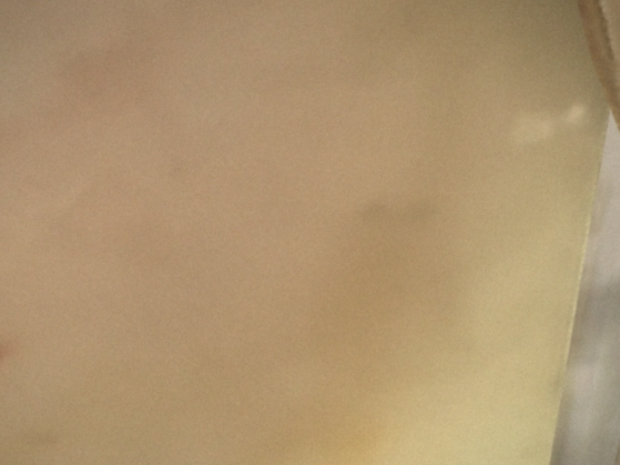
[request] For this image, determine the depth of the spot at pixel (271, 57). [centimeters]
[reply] ~23.3 cm
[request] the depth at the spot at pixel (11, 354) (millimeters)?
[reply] ~273 mm
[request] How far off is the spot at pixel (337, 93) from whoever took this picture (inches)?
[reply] ~9.5 in
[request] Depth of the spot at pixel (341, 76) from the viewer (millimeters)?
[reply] ~238 mm
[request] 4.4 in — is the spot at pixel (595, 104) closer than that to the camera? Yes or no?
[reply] no
